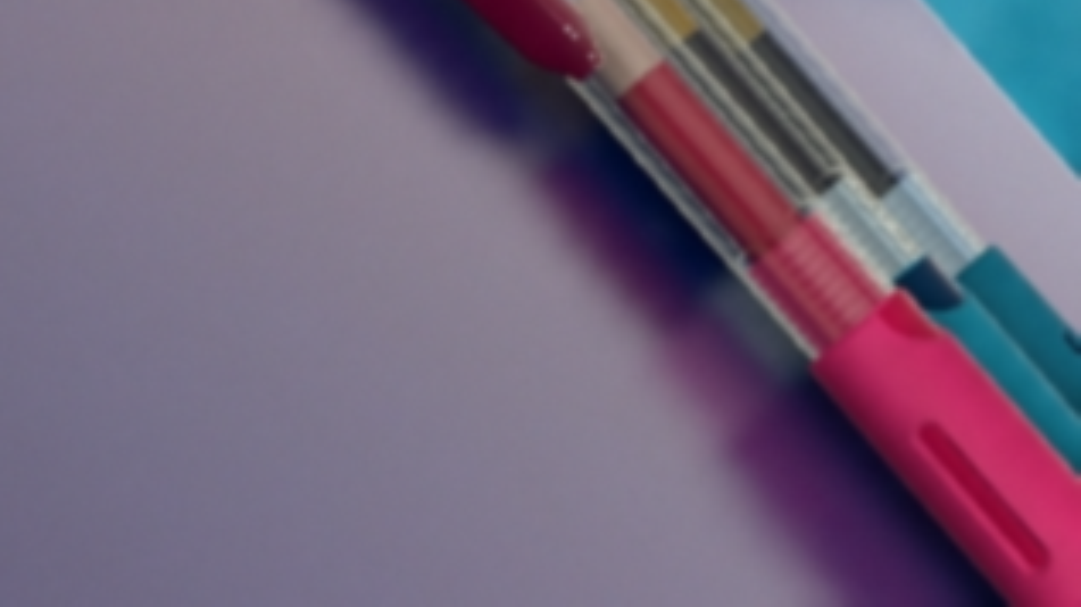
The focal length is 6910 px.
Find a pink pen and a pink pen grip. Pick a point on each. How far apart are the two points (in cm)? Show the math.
Pink pen: at (721, 172), depth ~ 57.8 cm
Pink pen grip: at (956, 431), depth ~ 57.4 cm
Offset in the image plane ~ 2.9 cm
Depth offset = 57.8 - 57.4 = 0.4 cm
Distance = sqrt(offset in the image plane**2 + depth offset**2) = sqrt(2.9**2 + 0.4**2) = 2.9 cm
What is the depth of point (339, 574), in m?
0.470
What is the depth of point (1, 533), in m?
0.432
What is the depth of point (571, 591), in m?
0.503
